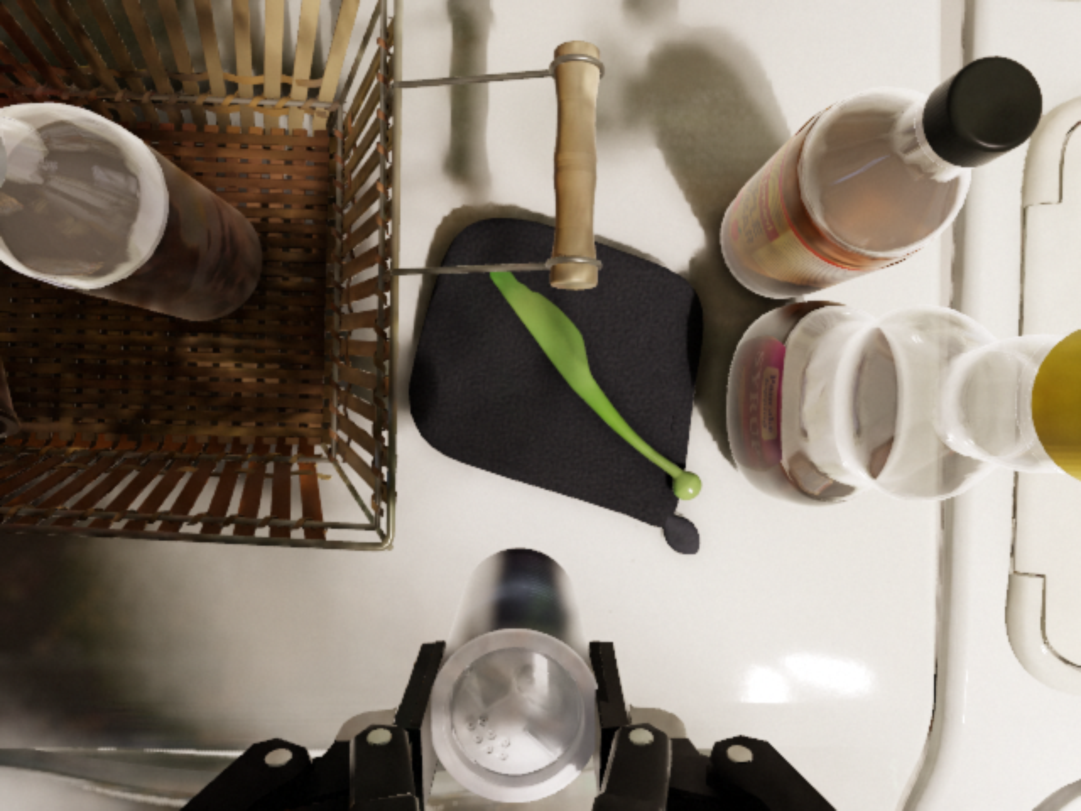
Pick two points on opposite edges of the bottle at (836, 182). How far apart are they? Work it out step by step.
Physical size ≈ 6.7 cm
Edges: (811, 118), (872, 271)
Size in pixels = sqrt((872 - 811)^2 + (271 - 118)^2) = 165 px
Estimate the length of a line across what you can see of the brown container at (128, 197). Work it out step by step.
Physical size ≈ 6.4 cm
Edges: (103, 297), (143, 140)
Size in pixels = sqrt((143 - 103)^2 + (297 - 140)^2) = 162 px
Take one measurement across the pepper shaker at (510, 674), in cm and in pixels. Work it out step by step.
Physical size ≈ 3.7 cm
Edges: (437, 670), (596, 679)
Size in pixels = sqrt((596 - 437)^2 + (679 - 670)^2) = 159 px
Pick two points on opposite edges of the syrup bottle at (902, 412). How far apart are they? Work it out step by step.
Physical size ≈ 6.6 cm
Edges: (902, 499), (904, 307)
Size in pixels = sqrt((904 - 902)^2 + (499 - 307)^2) = 192 px
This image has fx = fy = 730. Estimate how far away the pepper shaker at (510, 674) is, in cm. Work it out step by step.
Depth = focal length * physical size / size in pixels = 730 * 3.7 / 159 = 17.0 cm
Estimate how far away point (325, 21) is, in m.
0.40
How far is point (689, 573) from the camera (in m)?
0.41
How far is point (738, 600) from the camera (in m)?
0.41
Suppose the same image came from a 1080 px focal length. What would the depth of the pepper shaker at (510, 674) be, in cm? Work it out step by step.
Depth = focal length * physical size / size in pixels = 1080 * 3.7 / 159 = 25.1 cm
